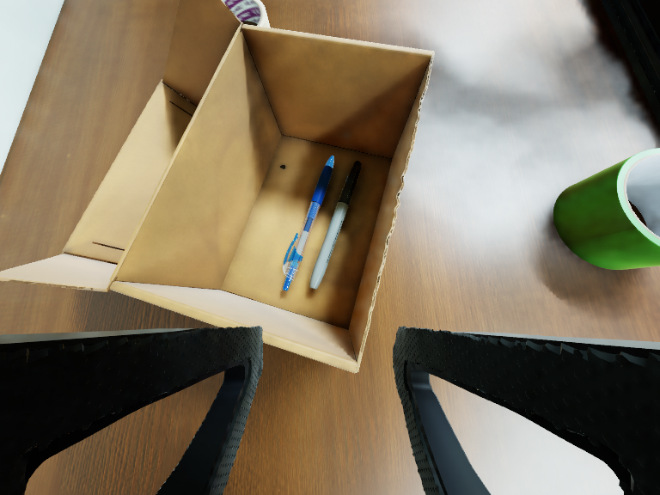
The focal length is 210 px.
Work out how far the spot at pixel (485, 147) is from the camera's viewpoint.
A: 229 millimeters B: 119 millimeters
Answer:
A
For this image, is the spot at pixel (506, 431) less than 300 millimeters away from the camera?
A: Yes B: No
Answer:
A
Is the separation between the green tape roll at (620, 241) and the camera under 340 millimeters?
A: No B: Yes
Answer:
B
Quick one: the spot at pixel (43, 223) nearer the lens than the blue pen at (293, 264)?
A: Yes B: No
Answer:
B
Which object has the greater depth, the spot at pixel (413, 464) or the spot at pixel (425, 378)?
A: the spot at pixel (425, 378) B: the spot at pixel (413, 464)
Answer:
B
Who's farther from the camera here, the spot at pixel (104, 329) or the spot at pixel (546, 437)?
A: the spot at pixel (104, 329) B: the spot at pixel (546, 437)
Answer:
A
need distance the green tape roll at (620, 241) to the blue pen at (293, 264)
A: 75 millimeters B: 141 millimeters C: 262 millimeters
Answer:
C
